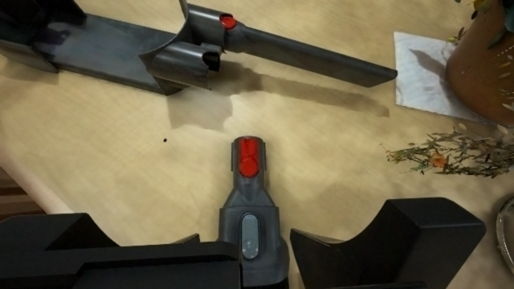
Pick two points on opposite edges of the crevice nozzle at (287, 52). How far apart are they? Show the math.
Actual span: about 20.4 cm
Endpoints: (224, 32), (383, 83)
Span in pixels = sqrt((383 - 224)^2 + (83 - 32)^2) = 167 px
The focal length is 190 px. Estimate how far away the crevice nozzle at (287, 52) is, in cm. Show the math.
Distance = focal length * actual span / span in pixels = 190 * 20.4 / 167 = 23.2 cm
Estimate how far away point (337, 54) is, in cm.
22.6
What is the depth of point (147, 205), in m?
0.208
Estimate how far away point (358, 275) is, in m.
0.067
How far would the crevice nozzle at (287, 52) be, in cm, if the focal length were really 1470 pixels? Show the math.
Distance = focal length * actual span / span in pixels = 1470 * 20.4 / 167 = 179.6 cm
